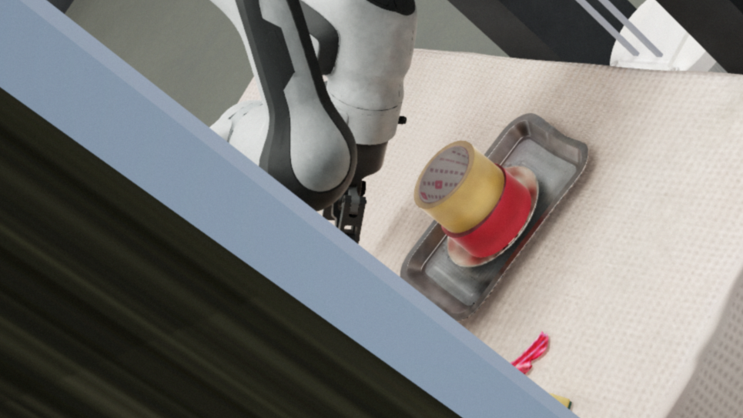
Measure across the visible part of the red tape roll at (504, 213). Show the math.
True span ≈ 10.0 cm
Edge pixels: (463, 248), (520, 182)
Apparent span = √((520 − 463)² + (248 − 182)²) = 87 px
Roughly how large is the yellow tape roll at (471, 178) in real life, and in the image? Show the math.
True span ≈ 9.3 cm
Edge pixels: (433, 219), (484, 155)
Apparent span = √((484 − 433)² + (219 − 155)²) = 82 px
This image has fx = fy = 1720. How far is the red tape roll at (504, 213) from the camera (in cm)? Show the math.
Depth = focal length × true span ÷ apparent span = 1720 × 10.0 ÷ 87 = 197.7 cm
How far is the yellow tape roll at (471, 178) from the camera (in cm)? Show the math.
Depth = focal length × true span ÷ apparent span = 1720 × 9.3 ÷ 82 = 195.1 cm
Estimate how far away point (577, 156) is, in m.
1.964
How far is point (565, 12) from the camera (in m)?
2.479
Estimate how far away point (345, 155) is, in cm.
167.1
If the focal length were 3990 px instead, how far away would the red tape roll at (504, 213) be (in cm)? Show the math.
Depth = focal length × true span ÷ apparent span = 3990 × 10.0 ÷ 87 = 458.6 cm
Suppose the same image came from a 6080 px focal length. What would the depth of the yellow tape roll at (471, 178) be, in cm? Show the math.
Depth = focal length × true span ÷ apparent span = 6080 × 9.3 ÷ 82 = 689.6 cm
